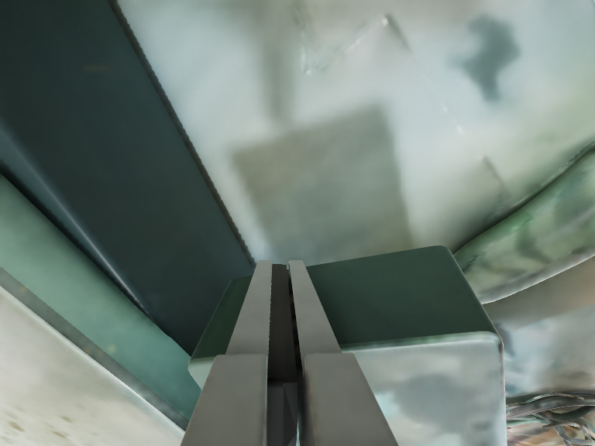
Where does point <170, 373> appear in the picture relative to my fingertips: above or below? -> Point <170, 373> appears below the fingertips in the picture.
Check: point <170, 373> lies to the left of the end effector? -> Yes.
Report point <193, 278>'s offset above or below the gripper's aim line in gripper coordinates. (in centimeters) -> The gripper should go 2.1 centimeters down.
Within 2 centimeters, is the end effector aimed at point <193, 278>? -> No.
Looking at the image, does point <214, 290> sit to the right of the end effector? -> No.
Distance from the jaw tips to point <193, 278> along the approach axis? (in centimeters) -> Point <193, 278>: 5.3 centimeters.
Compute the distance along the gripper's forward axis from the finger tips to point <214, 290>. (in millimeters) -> 62 millimeters or so.
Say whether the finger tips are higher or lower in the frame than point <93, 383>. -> The finger tips are higher in the frame.
